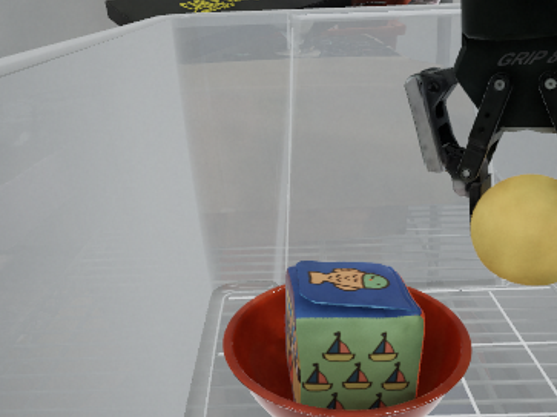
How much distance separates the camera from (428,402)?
321 mm

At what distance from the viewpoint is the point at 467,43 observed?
12.59 inches

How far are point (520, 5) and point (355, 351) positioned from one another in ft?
0.670

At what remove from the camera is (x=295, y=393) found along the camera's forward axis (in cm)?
36.8

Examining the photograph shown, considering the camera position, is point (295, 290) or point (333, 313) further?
point (295, 290)

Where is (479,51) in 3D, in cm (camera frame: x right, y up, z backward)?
(11.0, 8.6, -31.8)

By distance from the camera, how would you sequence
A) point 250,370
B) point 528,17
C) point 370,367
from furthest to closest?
point 250,370, point 370,367, point 528,17

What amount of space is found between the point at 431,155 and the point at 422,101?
0.107 ft

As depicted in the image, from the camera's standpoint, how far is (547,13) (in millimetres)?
271

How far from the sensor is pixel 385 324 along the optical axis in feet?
1.120

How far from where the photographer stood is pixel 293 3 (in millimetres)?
661

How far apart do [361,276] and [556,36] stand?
0.180 meters

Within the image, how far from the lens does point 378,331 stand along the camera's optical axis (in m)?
0.341

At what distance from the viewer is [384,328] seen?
0.341m

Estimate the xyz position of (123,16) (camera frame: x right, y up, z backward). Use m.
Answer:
(-0.168, 0.209, -0.636)

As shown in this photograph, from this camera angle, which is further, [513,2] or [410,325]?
[410,325]

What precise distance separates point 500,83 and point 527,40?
25 mm
